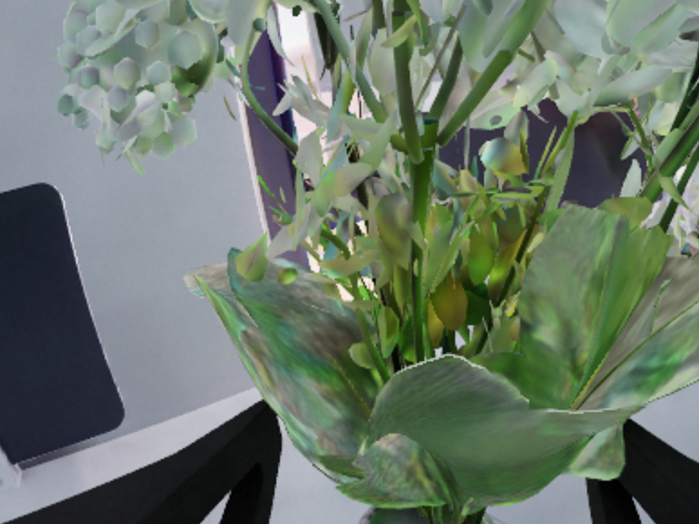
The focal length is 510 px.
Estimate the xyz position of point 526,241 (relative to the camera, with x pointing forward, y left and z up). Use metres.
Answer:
(0.095, -0.035, 0.004)

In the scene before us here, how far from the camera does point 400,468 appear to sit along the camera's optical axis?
9.4 centimetres

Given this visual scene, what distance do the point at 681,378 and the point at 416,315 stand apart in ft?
0.151

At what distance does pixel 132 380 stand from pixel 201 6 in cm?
64.4

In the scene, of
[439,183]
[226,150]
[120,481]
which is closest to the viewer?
[120,481]

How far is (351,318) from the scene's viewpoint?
122 millimetres

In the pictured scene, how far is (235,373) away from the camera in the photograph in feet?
2.306

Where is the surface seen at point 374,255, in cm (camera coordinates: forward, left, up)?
(8.3, -0.4, 0.1)

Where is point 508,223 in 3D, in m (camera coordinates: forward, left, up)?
(0.109, -0.035, 0.009)

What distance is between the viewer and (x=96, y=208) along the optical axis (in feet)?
1.970

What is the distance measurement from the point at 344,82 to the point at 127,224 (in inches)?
24.55

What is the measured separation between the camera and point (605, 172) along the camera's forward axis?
2.597 feet

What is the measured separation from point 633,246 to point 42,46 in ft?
2.321

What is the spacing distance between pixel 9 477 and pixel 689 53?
22.42 inches

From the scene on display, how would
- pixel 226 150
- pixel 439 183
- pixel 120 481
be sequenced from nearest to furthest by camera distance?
pixel 120 481 < pixel 439 183 < pixel 226 150

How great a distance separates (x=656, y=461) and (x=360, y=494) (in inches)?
2.13

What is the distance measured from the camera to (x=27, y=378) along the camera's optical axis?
418mm

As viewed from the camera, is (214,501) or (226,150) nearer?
(214,501)

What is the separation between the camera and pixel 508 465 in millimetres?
71

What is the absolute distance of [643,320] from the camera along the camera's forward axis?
0.298 ft

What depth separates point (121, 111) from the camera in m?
0.082

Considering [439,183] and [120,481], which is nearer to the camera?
[120,481]
